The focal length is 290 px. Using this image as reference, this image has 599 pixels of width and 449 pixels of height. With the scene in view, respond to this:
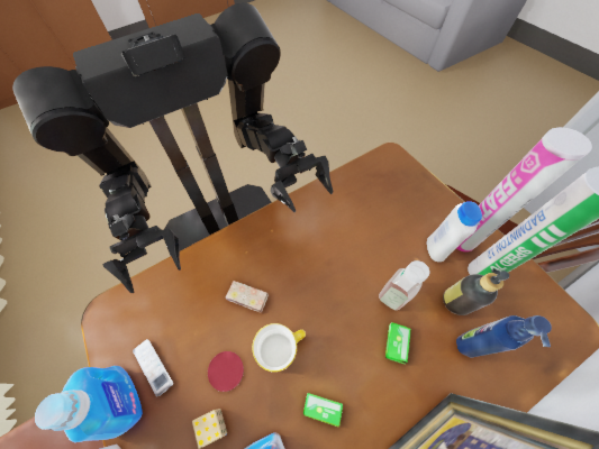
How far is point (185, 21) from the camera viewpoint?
1.856ft

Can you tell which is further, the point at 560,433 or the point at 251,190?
the point at 251,190

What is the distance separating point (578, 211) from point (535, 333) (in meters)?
0.225

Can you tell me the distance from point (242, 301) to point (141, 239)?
0.319 m

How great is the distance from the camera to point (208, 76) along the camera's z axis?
58.3 cm

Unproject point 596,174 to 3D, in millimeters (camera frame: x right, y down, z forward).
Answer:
(486, -83, 514)

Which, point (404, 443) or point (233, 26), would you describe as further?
point (404, 443)

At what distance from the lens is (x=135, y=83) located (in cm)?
51.5

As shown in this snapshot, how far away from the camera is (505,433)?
0.505 meters

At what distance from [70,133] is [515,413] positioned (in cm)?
93.1

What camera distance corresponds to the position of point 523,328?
57.0 centimetres

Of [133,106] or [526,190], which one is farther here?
[526,190]

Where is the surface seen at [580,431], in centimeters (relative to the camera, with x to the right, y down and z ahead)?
(36.6, 27.2, 40.8)

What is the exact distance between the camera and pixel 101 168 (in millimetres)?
674

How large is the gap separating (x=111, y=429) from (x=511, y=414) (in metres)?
0.745

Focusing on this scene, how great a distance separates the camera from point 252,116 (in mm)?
927

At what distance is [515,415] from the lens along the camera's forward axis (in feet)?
1.651
